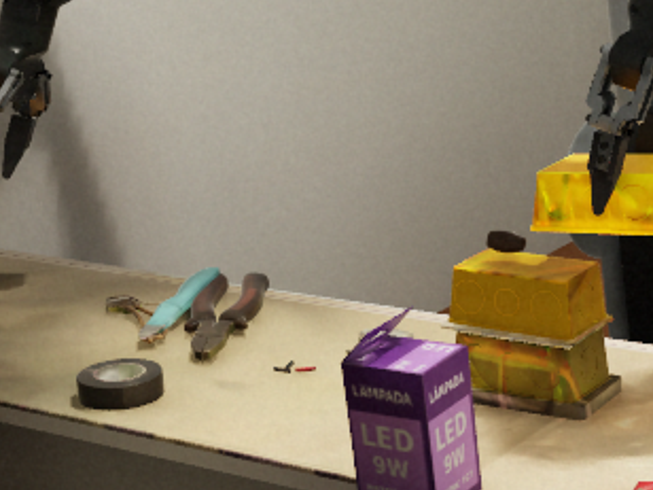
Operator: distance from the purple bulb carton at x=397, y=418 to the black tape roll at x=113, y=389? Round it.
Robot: 0.3 meters
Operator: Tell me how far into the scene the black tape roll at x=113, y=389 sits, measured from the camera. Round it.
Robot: 1.3 meters
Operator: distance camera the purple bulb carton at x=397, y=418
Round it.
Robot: 1.0 meters
